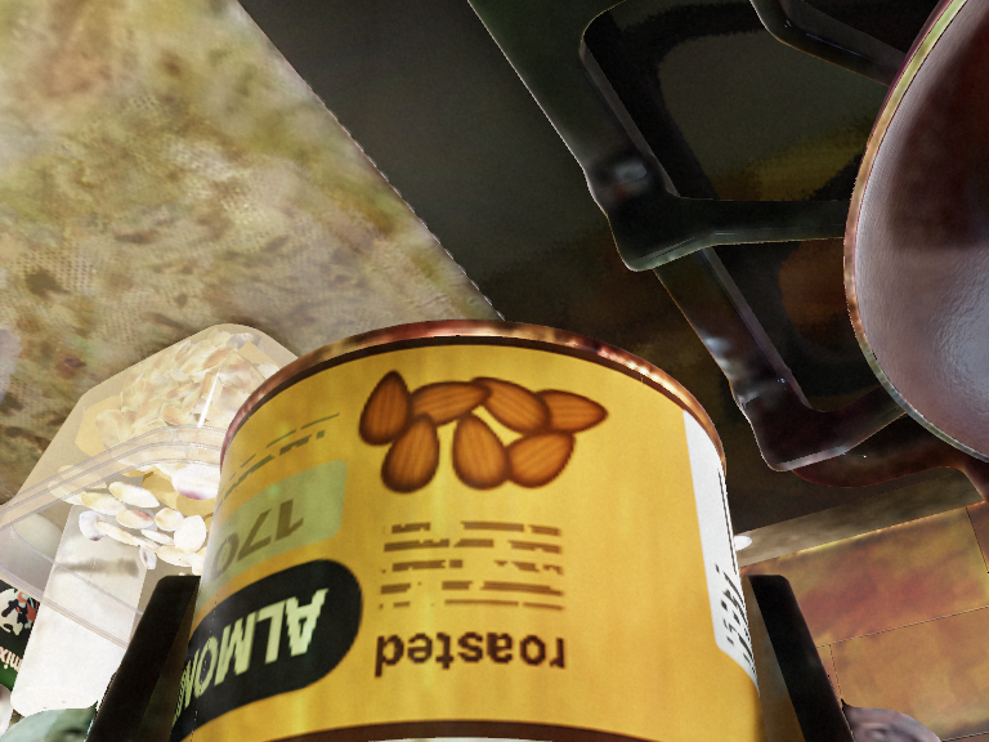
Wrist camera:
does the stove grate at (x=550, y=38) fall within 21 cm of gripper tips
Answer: Yes.
